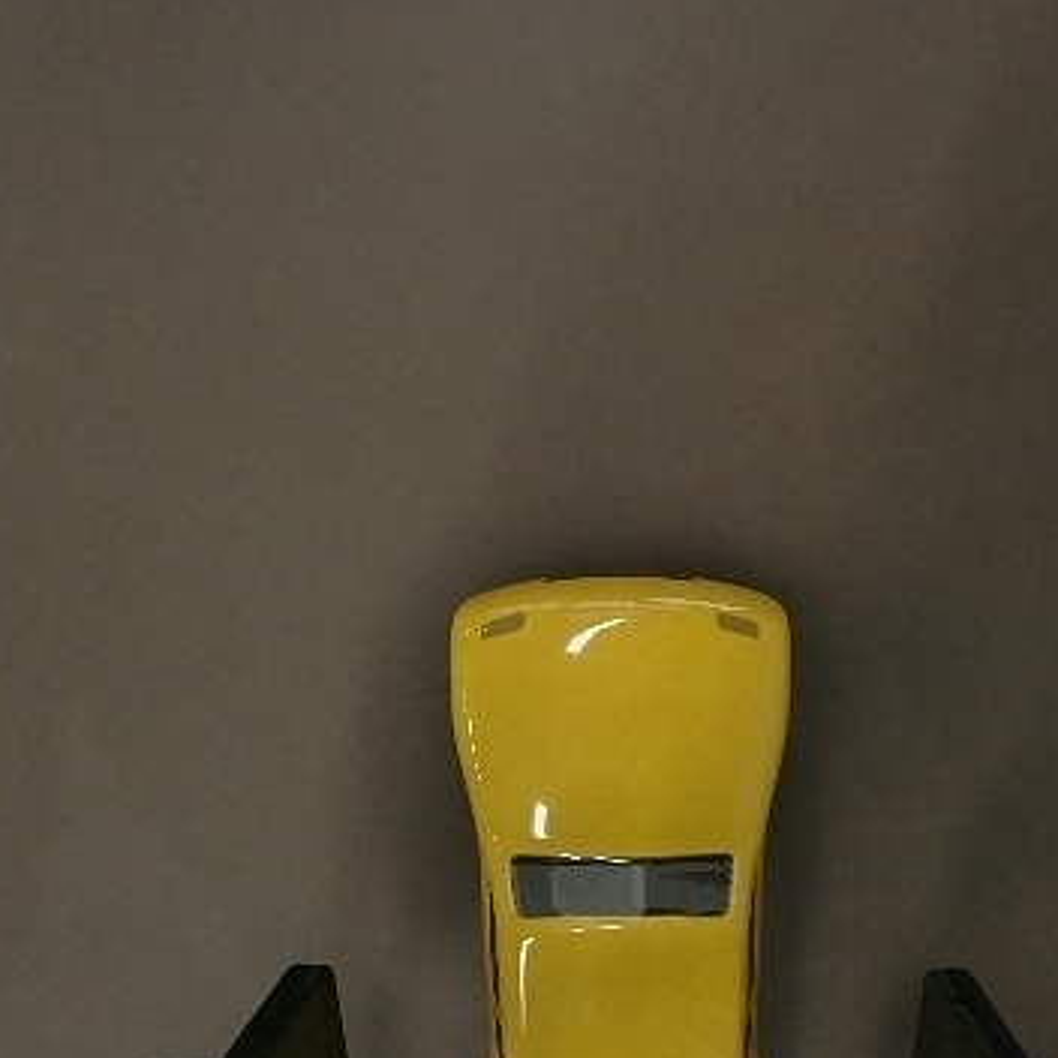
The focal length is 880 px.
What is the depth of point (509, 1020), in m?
0.11
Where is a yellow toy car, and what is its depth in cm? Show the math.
Location: (590, 755)
Opposite edges: (480, 886), (762, 886)
Size in pixels = 762 − 480 = 282 px
Real size ≈ 3.8 cm
Distance = focal length × real size ÷ size in pixels = 880 × 3.8 ÷ 282 = 11.9 cm
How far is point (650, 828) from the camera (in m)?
0.11
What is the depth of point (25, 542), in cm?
13.2
